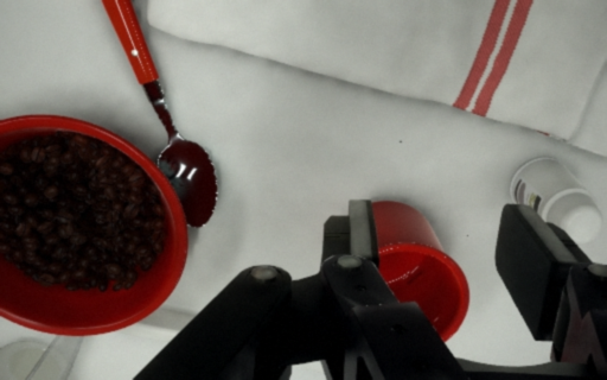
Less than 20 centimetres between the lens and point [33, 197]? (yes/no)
No.
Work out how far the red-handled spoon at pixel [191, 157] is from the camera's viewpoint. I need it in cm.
40.2
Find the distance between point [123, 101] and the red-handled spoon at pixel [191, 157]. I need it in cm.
6.0
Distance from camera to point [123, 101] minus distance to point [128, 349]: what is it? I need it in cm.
-9.5
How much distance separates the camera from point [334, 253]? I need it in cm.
13.8
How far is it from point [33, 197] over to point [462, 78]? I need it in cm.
30.3
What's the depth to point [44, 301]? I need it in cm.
40.4
